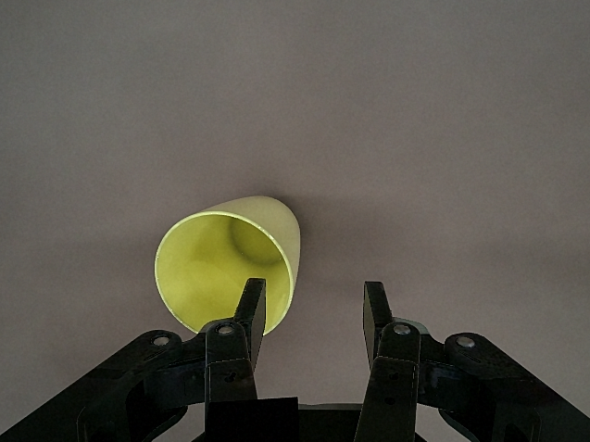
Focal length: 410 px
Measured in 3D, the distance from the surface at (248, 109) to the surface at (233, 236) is 0.090 meters.
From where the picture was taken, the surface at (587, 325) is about 0.279 meters away.
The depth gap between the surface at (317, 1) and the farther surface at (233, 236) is 0.050 meters.
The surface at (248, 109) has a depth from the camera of 0.282 meters.
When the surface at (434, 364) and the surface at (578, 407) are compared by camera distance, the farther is the surface at (578, 407).
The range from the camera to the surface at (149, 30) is 0.280 meters.
